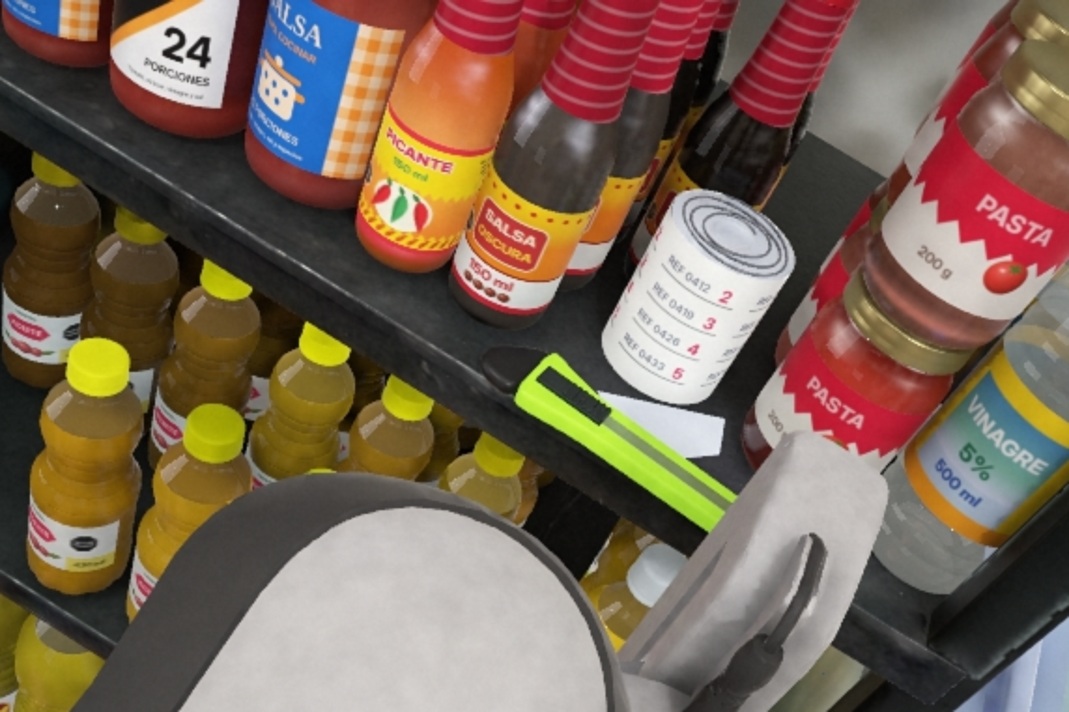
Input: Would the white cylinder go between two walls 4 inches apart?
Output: yep
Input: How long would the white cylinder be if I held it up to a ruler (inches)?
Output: 3.7
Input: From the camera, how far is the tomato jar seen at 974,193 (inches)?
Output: 14.3
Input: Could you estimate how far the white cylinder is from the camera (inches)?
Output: 17.3
